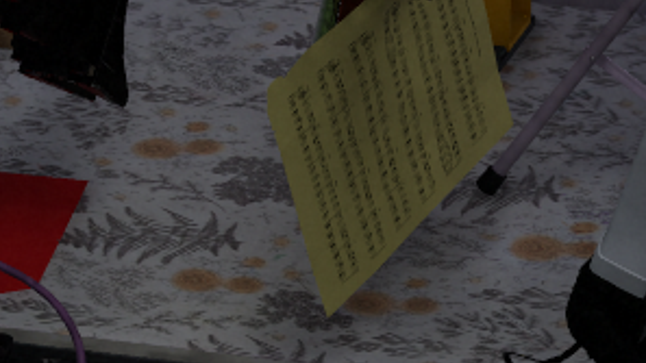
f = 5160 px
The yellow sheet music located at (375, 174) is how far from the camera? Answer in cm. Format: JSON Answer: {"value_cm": 414}
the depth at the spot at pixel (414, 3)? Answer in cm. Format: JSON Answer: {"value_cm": 415}
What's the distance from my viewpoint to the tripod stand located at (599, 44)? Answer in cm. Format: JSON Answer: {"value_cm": 435}
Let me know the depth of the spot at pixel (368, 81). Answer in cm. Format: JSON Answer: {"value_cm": 411}
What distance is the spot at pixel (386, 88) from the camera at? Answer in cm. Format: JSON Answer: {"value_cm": 413}
